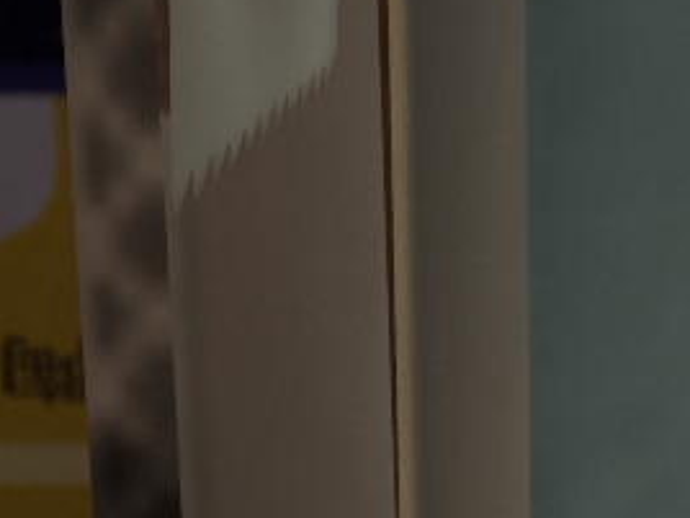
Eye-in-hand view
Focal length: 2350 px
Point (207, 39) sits 0.08 metres from the camera.
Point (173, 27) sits 0.08 metres from the camera.
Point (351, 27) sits 0.12 metres from the camera.
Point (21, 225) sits 0.18 metres from the camera.
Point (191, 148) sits 0.08 metres from the camera.
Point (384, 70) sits 0.13 metres from the camera.
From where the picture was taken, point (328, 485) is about 0.11 metres away.
